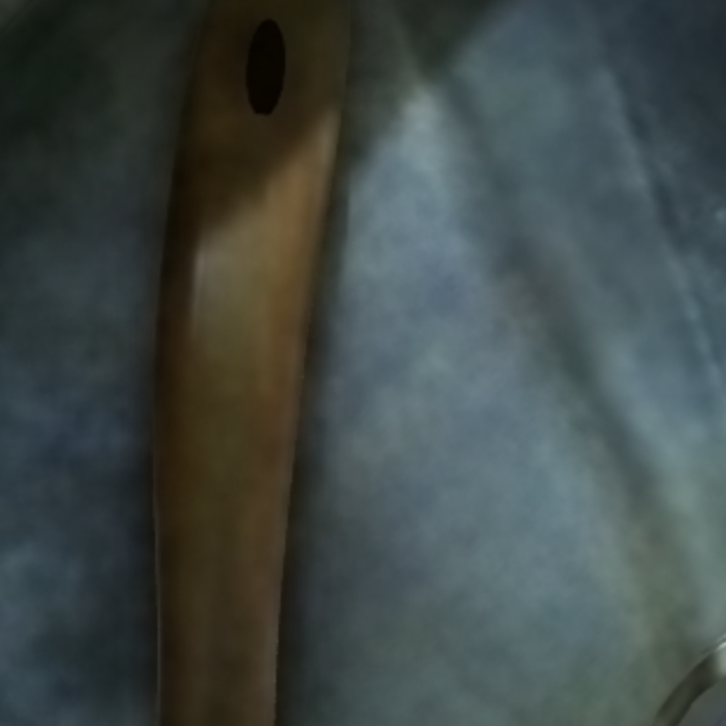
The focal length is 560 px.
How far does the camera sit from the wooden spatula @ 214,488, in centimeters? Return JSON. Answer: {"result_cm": 10.1}
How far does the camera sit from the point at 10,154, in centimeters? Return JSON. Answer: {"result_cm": 11.2}
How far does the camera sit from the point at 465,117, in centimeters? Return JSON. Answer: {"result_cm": 14.0}
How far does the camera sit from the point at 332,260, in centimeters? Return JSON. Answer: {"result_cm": 12.9}
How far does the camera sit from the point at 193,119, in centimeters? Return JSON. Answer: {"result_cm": 11.2}
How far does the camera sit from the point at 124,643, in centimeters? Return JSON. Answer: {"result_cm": 11.0}
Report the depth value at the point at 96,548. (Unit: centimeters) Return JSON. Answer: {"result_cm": 11.0}
